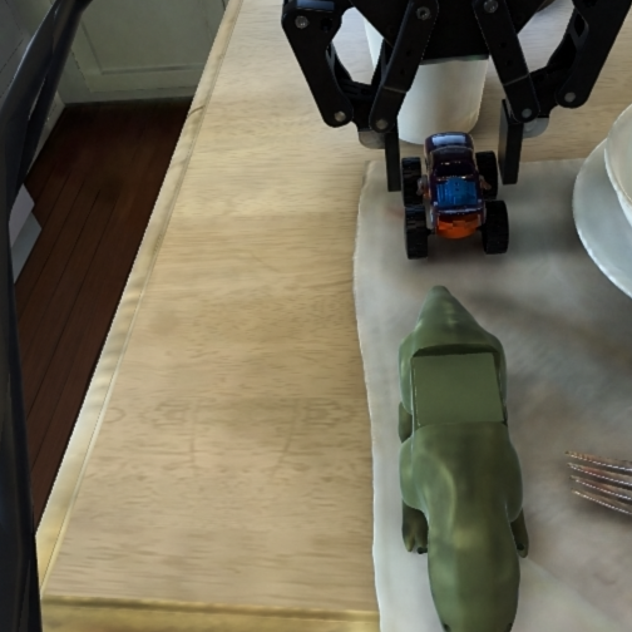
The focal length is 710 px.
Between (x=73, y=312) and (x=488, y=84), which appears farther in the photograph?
(x=73, y=312)

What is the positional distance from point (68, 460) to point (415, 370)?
17.1cm

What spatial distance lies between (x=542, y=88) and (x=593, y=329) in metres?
0.111

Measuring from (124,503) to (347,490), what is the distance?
0.315ft

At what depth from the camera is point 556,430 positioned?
29.7 cm

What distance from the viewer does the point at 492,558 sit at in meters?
0.224

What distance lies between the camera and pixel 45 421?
145.2 cm

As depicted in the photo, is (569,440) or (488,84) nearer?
(569,440)

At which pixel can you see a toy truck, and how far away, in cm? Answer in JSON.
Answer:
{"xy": [474, 177], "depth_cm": 34.2}

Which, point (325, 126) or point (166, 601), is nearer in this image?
point (166, 601)

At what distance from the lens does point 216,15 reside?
1.834 m

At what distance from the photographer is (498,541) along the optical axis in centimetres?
22.7

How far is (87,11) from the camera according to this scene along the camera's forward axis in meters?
1.872

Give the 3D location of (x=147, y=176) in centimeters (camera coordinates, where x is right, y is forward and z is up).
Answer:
(-46.0, 193.0, 38.2)

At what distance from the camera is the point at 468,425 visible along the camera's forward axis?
0.792ft

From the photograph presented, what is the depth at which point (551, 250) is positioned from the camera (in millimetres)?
362

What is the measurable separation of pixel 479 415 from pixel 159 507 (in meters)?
0.143

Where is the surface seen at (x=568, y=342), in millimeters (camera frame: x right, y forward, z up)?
(116, 323, -12)

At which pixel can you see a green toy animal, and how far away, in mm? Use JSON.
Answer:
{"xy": [439, 393], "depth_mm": 256}
